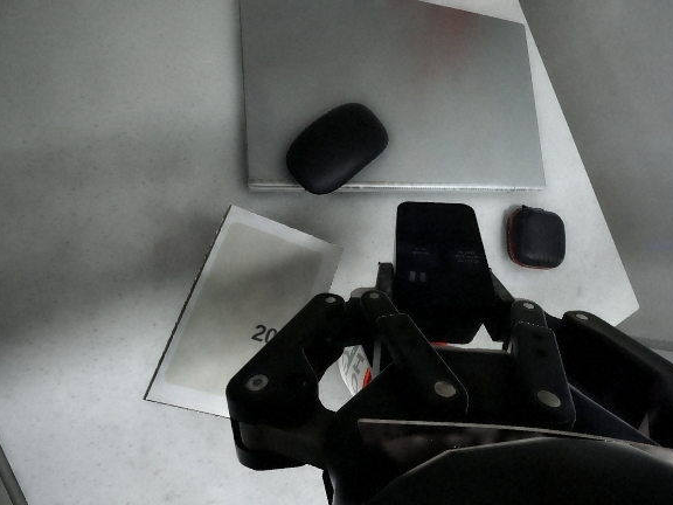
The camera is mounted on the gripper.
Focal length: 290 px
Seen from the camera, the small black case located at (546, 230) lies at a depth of 12.4 inches.
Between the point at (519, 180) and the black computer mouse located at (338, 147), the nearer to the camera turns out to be the black computer mouse located at (338, 147).
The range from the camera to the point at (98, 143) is 11.1 inches.
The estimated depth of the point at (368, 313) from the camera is 4.4 inches.
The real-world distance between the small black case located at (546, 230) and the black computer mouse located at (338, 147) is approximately 10.5 inches.
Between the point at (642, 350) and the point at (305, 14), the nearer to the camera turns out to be the point at (642, 350).
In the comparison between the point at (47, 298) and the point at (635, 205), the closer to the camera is the point at (47, 298).
